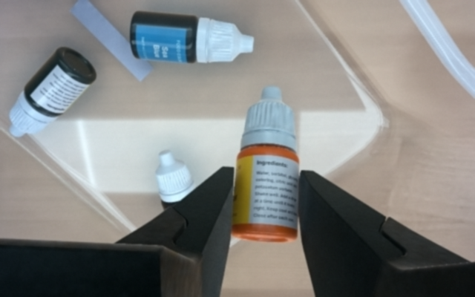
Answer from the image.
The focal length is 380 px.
remaining end effector advance to the blue-labeled food color bottle at 189,35: 4.9 cm.
left/right shift for the black food color bottle at 59,91: Left: 8.1 cm.
the blue-labeled food color bottle at 189,35 in-plane fingertip correction: Left: 2.7 cm and up: 3.6 cm.
fingertip plane to the black food color bottle at 59,91: 5.1 cm.
